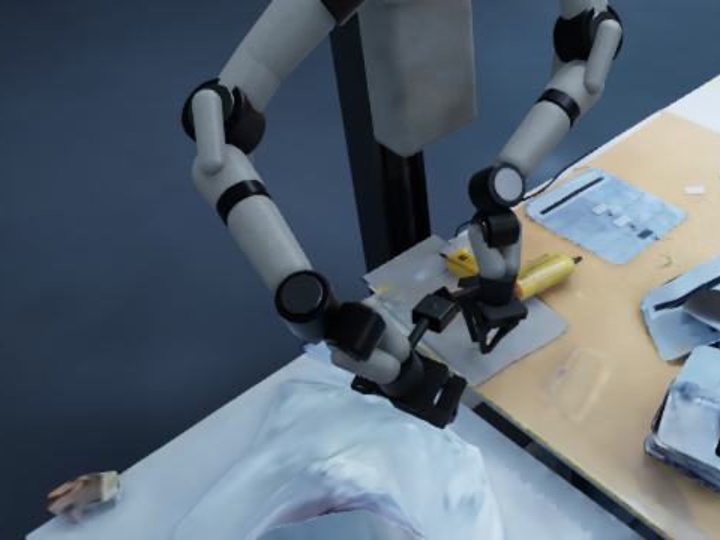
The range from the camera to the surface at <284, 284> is 1026 mm.
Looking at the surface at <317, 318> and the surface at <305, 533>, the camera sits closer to the surface at <317, 318>.
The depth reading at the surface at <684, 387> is 1191 mm.
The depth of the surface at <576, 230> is 1617 mm.
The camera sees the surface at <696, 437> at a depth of 1165 mm.
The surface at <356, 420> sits 1381 mm from the camera.
